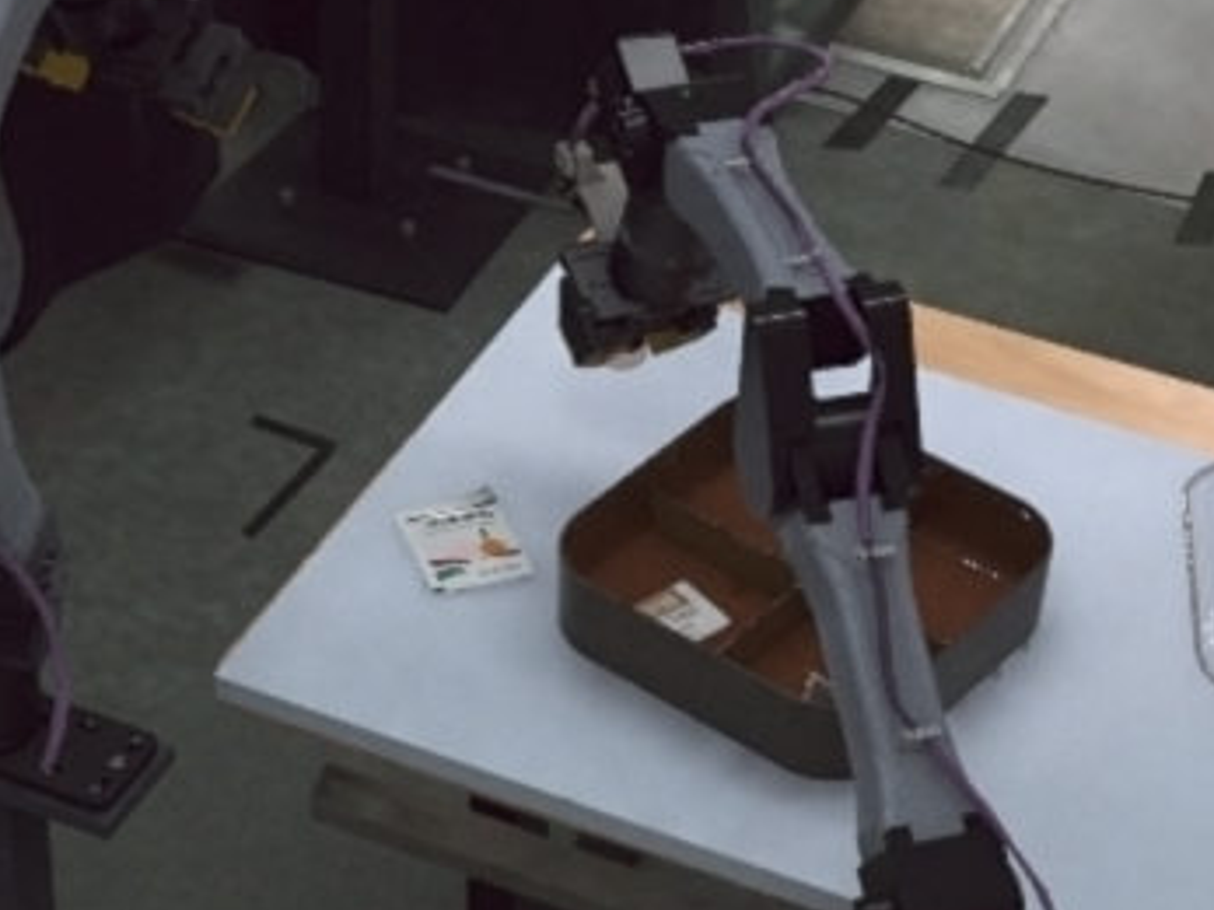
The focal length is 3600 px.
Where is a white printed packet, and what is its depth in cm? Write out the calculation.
Position in the image: (449, 540)
Edge pixels: (416, 556), (510, 529)
Apparent size = √((510 − 416)² + (556 − 529)²) = 98 px
Physical size ≈ 6.7 cm
Distance = focal length × physical size / apparent size = 3600 × 6.7 / 98 = 246.1 cm
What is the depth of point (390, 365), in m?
3.513
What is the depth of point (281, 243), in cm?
365.2
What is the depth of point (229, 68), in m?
2.176
